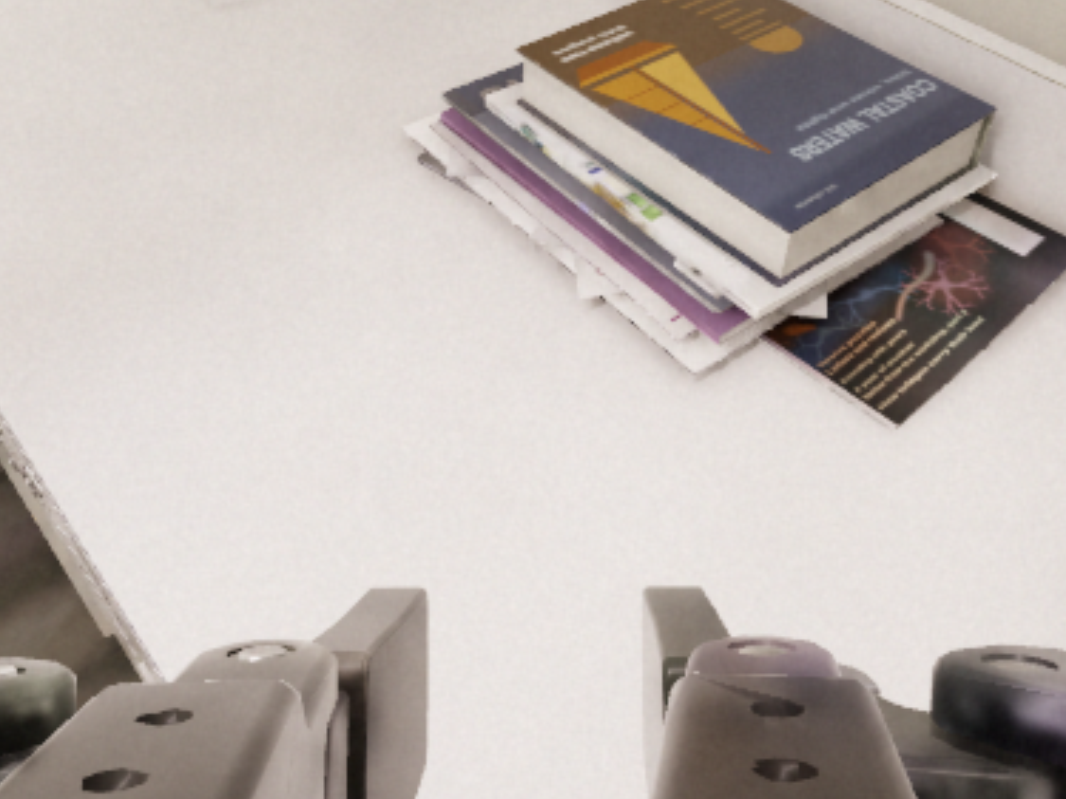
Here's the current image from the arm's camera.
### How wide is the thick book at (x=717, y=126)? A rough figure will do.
Approximately 25 cm

